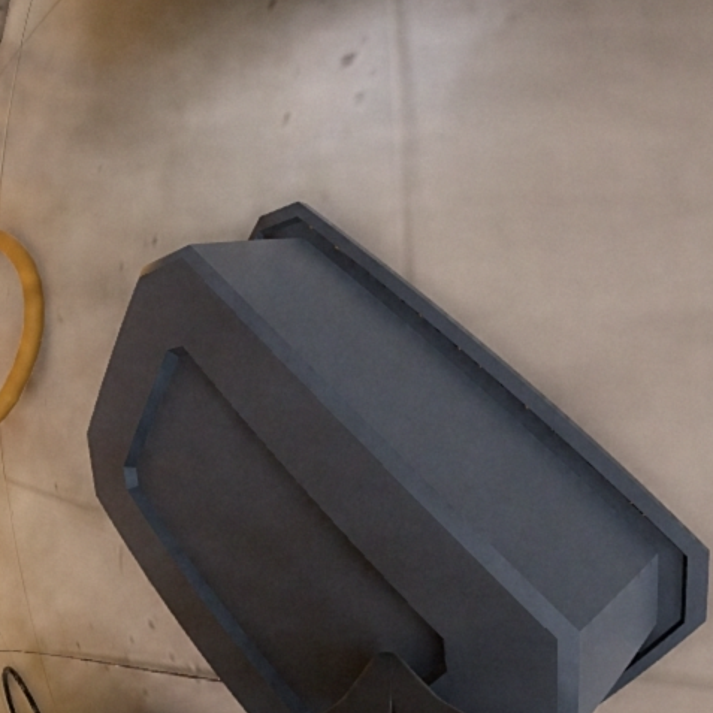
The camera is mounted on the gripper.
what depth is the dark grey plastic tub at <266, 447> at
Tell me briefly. 5.0 inches, roughly.
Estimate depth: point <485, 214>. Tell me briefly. 5.9 inches or so.
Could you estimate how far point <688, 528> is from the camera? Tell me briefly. Somewhere near 4.6 inches.
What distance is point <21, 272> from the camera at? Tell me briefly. Around 12.9 inches.
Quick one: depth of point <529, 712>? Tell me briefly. Close to 3.4 inches.
